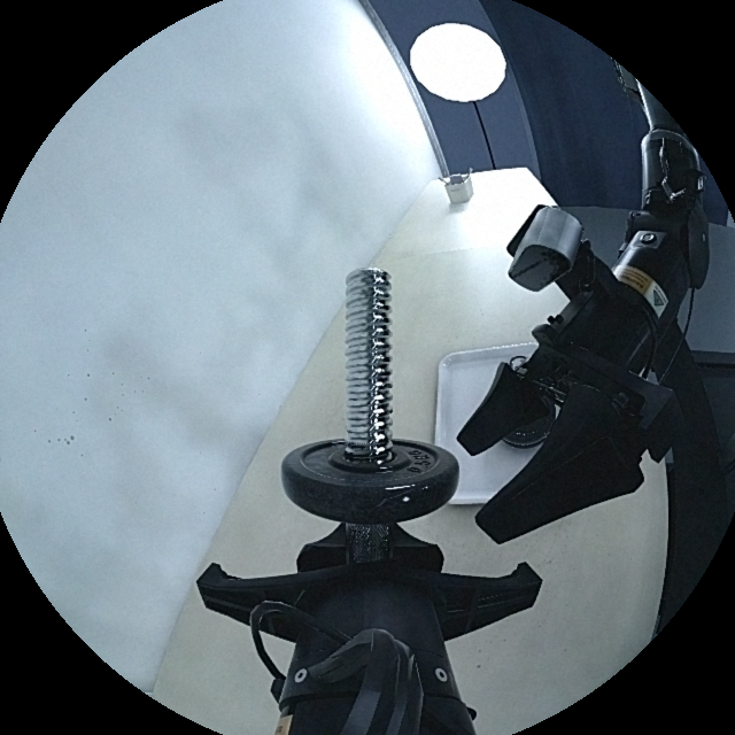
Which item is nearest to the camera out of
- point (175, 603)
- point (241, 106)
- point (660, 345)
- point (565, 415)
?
point (565, 415)

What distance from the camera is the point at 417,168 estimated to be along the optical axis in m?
1.428

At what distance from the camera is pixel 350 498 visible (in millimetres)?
91

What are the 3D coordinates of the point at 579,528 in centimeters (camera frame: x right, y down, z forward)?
(25.2, 19.2, 21.3)

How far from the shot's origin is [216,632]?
251mm

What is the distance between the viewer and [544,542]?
8.86 inches

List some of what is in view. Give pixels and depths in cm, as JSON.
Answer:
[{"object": "silver dumbbell bar", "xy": [369, 404], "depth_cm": 12.5}, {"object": "black plate", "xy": [400, 493], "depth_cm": 9.3}]

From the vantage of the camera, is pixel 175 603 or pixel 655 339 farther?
pixel 175 603

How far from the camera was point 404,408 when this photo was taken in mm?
448

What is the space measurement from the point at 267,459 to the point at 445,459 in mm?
451

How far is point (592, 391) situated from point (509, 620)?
0.994 feet

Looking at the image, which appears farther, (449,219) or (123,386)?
(449,219)

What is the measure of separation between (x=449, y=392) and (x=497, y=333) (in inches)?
6.32

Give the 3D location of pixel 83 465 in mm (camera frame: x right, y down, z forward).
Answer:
(-407, 141, 216)

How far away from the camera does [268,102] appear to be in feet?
1.451

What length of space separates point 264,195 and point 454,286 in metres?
0.500

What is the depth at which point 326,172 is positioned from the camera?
0.680 metres

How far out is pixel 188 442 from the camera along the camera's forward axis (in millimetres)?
384
